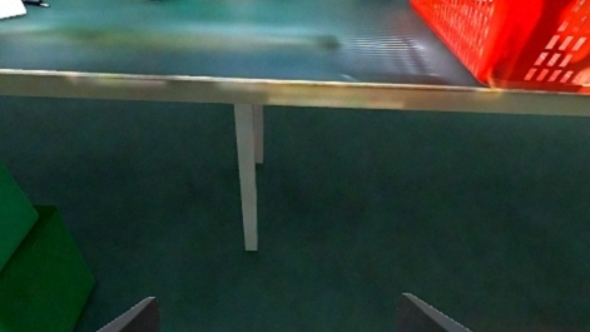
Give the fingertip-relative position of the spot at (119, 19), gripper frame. left by 209 mm; up by 136 mm; forward by 374 mm
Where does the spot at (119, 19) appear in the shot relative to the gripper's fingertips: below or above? above
